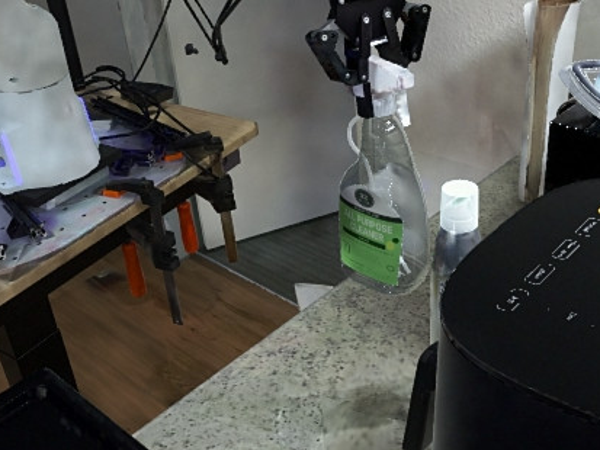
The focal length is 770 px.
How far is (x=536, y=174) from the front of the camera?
3.537 feet

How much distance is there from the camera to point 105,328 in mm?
2336

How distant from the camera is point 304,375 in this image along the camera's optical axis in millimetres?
839

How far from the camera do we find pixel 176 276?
254.4cm

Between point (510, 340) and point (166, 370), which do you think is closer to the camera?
point (510, 340)

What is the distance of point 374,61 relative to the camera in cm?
79.0

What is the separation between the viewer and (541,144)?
1.053 meters

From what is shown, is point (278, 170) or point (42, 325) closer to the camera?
point (42, 325)

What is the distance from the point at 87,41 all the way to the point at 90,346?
0.938 meters

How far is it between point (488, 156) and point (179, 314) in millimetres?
612

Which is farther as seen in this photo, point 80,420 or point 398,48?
point 398,48

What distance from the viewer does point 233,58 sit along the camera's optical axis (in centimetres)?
233.7

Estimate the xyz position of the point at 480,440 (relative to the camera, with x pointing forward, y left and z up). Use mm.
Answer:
(442, -101, -122)

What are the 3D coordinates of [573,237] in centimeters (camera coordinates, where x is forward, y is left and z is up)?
(51.0, -17.7, -0.8)

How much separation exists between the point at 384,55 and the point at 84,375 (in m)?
1.640

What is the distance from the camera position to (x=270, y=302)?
93.80 inches

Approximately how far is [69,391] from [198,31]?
167.1 cm
